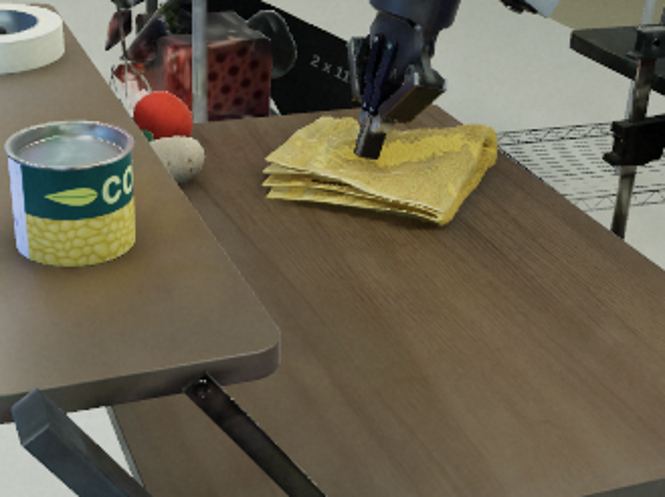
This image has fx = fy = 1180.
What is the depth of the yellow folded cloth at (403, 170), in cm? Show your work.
True size ~ 19.2 cm
Edges: (271, 165), (484, 174)
Apparent size = sqrt((484 - 271)**2 + (174 - 165)**2) = 213 px
Depth = focal length * true size / apparent size = 1180 * 19.2 / 213 = 106.4 cm
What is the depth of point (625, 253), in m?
0.94
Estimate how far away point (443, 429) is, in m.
0.71
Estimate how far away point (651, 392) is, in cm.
75.6
